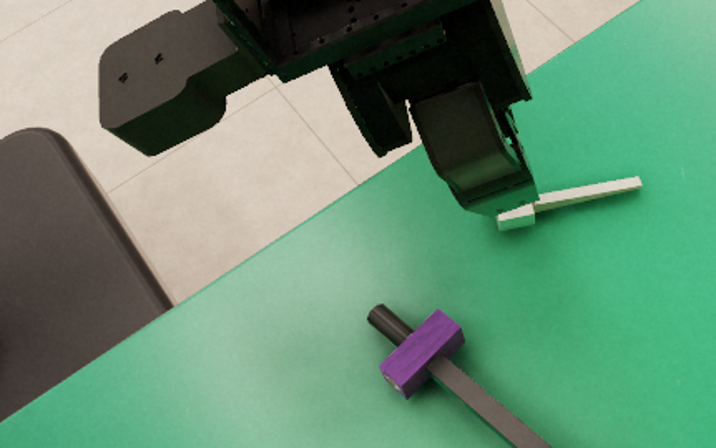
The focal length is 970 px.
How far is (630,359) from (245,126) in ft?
3.987

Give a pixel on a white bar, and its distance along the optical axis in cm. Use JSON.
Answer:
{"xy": [527, 218], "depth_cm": 56.0}

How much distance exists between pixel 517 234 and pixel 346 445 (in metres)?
0.157

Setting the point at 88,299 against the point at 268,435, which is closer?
the point at 268,435

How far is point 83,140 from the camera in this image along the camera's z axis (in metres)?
1.703

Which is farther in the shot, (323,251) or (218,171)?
(218,171)

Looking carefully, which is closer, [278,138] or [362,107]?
[362,107]

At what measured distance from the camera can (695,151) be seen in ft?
1.893

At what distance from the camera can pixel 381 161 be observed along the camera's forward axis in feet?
5.201

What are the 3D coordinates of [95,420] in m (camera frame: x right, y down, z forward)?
(-0.148, 0.111, 0.550)

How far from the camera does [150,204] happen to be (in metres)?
1.614

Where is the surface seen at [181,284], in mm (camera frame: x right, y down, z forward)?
(-277, 95, 1531)

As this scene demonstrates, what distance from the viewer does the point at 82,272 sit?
1.269 meters

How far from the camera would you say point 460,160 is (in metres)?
0.426

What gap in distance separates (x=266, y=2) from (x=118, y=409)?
10.37 inches

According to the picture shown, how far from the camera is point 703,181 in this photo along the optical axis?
566 mm

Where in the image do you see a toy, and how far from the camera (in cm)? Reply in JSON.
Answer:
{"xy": [432, 345], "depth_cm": 51.9}

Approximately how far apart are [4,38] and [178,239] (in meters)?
0.613

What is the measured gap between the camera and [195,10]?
1.335 feet
